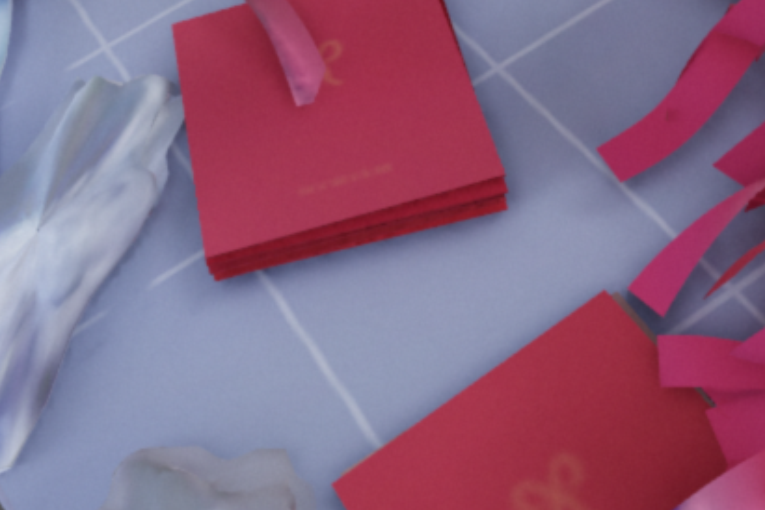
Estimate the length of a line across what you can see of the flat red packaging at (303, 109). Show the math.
Actual size ≈ 13.9 cm
Endpoints: (188, 143), (463, 64)
Apparent size = √((463 − 188)² + (143 − 64)²) = 286 px
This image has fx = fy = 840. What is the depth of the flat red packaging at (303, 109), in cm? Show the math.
Depth = focal length × actual size / apparent size = 840 × 13.9 / 286 = 40.8 cm
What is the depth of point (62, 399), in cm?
38.3
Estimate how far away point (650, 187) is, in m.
0.388
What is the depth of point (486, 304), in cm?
37.2
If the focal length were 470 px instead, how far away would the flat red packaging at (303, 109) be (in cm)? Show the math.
Depth = focal length × actual size / apparent size = 470 × 13.9 / 286 = 22.8 cm
